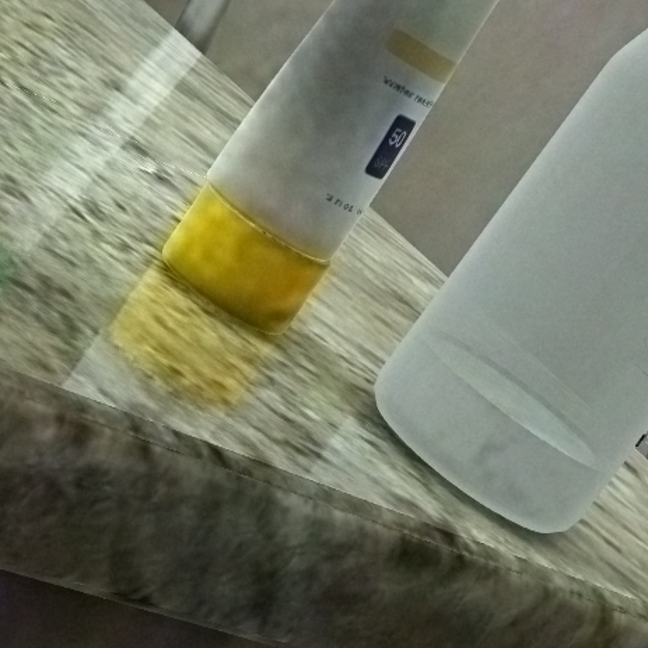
[request] Estimate depth: the large white tube near (370,118). Use centimeters. Just the number.
[reply] 55.1
[request] how much farther is pixel (167,48) compared to pixel (405,289)
Use centimeters. Just the number.
[reply] 16.2
[request] How big is the depth gap between pixel (452,125) and pixel (263,505), in centimeters? Just the number.
[reply] 77.6
[request] What is the depth value of the translucent plastic bottle near (644,254), in centimeters? Just the number.
[reply] 53.0
[request] Find the distance between pixel (76,293) and the camera. Use centimeters. Just the number.
[reply] 49.3
[request] How far into the scene is pixel (420,557), counting from the camera, in centimeters? Just the number.
[reply] 49.8
